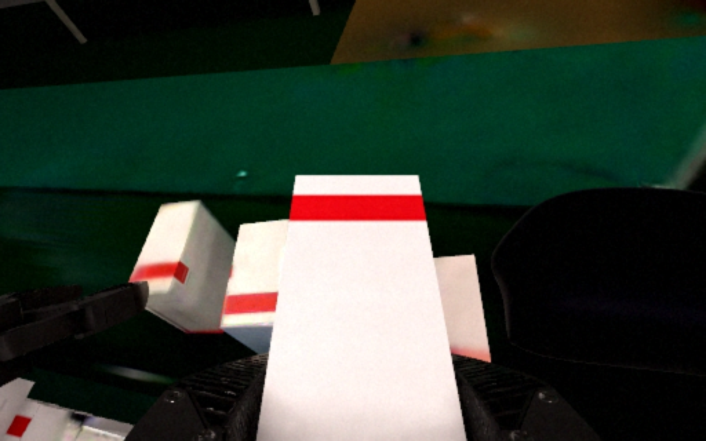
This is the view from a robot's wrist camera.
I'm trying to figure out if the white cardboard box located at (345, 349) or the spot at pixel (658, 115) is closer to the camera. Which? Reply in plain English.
Between the white cardboard box located at (345, 349) and the spot at pixel (658, 115), the one that comes first in depth is the white cardboard box located at (345, 349).
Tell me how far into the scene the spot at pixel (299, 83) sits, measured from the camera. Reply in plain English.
The spot at pixel (299, 83) sits 85.0 cm from the camera.
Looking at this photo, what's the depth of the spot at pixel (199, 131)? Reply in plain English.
As far as I can tell, the spot at pixel (199, 131) is 83.1 cm from the camera.
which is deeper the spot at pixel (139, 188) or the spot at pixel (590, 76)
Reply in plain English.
Between the spot at pixel (139, 188) and the spot at pixel (590, 76), the object deeper in the scene is the spot at pixel (139, 188).
